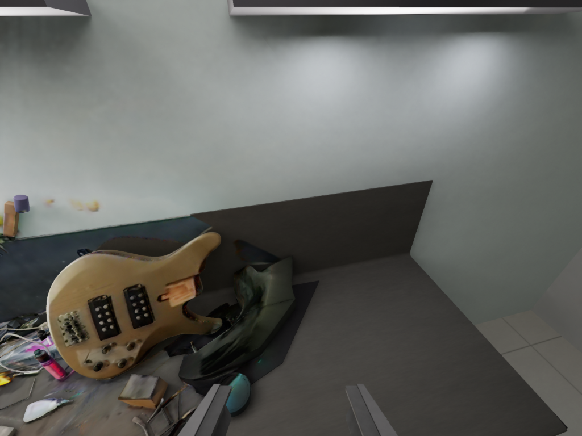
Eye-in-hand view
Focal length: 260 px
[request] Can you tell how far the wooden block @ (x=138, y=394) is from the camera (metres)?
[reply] 0.595 m
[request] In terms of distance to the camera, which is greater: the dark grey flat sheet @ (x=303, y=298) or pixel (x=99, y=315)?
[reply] the dark grey flat sheet @ (x=303, y=298)
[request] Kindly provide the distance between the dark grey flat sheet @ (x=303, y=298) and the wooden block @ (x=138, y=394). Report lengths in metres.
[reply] 0.501 m
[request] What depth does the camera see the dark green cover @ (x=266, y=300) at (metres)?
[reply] 0.788 m
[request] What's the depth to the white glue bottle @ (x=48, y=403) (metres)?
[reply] 0.616 m
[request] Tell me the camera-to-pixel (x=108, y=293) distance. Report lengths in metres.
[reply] 0.645 m
